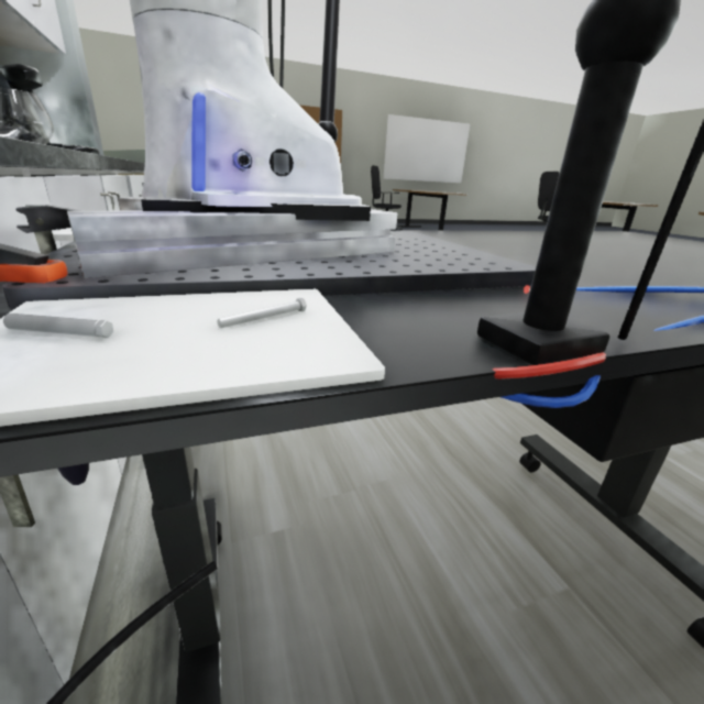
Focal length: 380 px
### Next, the distance between the spot at 630,554 and the wall cupboard door at 54,35. Reply in plain English.
It comes to 2895 mm.

### Could you check which is nearer to the camera, the grey rod at 83,326 or the spot at 509,268? Reply in plain English.
Looks like the grey rod at 83,326.

### What is the Euclidean distance between the spot at 300,287 and the grey rod at 83,326? Reply in plain English.
Just about 154 mm.

### How far into the scene is the wall cupboard door at 54,35, counting from the camera? Reply in plain English.
Roughly 1682 mm from the viewpoint.

### Could you tell me how far apart the spot at 205,138 and the spot at 509,268 really are? Reply in plain English.
~305 mm

### distance from the spot at 78,538 to the spot at 151,667? Reply in plain English.
They're about 279 mm apart.

### Compute the depth of the spot at 78,538 in camera coordinates. Reply in plain English.
It's roughly 669 mm from the lens.

